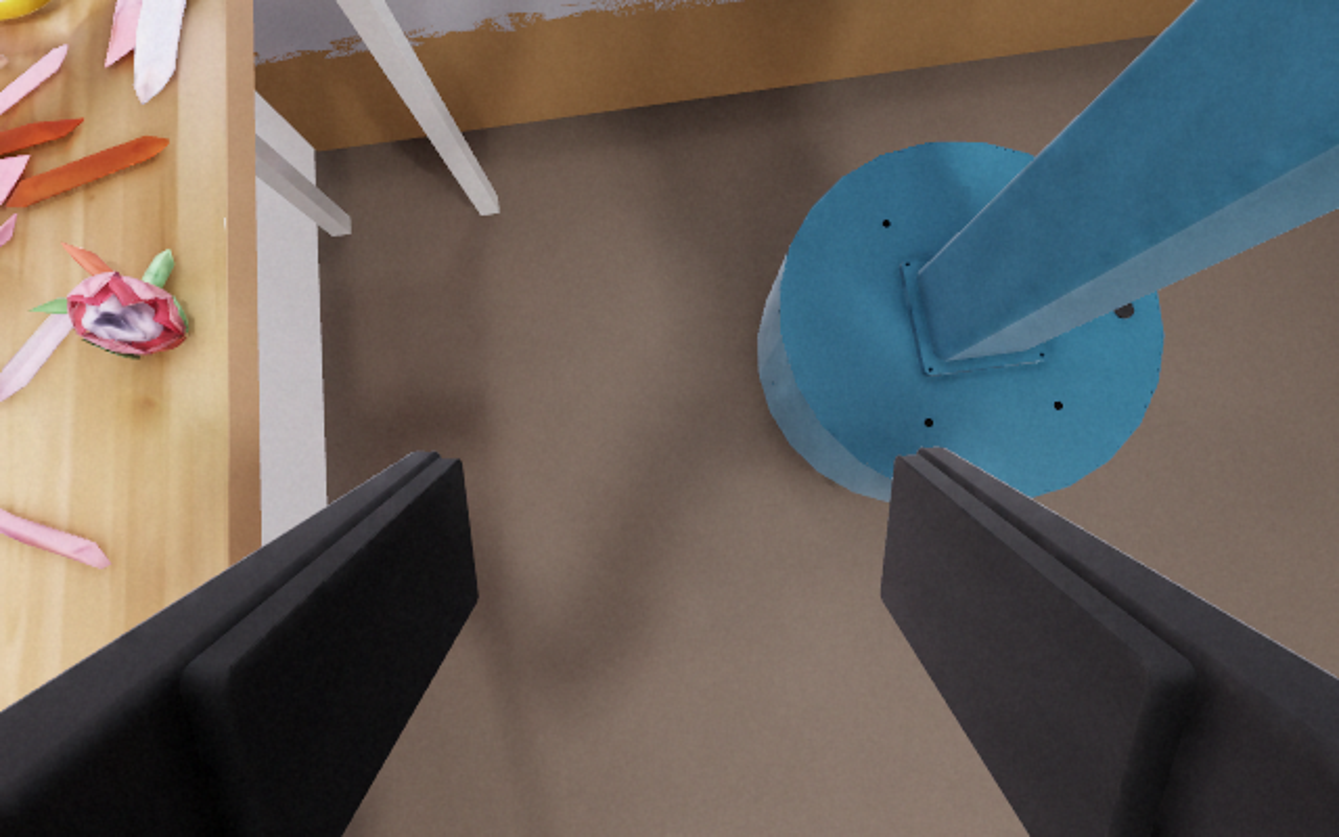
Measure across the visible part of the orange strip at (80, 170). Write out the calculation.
True span ≈ 10.3 cm
Edges: (8, 199), (164, 138)
Span in pixels = √((164 − 8)² + (199 − 138)²) = 168 px
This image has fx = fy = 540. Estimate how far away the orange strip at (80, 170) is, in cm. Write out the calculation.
Distance = focal length × true span / span in pixels = 540 × 10.3 / 168 = 33.1 cm
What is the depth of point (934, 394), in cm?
77.1
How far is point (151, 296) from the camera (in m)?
0.303
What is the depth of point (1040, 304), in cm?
55.7
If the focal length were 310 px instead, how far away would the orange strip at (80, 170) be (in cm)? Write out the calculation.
Distance = focal length × true span / span in pixels = 310 × 10.3 / 168 = 19.0 cm
